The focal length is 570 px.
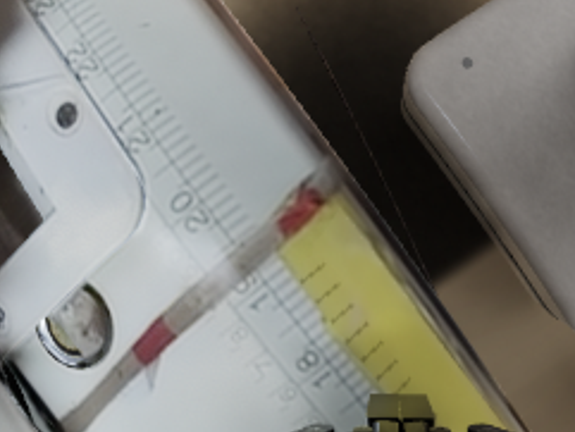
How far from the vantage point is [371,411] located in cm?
12.2

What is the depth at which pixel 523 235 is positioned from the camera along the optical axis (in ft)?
1.849

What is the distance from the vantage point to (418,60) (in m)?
0.574

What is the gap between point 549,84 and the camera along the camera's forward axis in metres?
0.548

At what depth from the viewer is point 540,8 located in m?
0.544

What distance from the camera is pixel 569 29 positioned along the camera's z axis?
21.27 inches

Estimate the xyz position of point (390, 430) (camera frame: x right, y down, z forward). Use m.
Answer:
(0.020, 0.044, 0.110)

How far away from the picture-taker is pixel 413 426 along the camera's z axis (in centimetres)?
11.2

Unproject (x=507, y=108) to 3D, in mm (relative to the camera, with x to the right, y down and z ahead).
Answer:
(223, -117, 557)

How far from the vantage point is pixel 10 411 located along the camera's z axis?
0.140 meters

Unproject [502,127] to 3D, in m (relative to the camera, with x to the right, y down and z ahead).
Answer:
(0.219, -0.096, 0.559)

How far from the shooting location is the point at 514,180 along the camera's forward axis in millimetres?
560
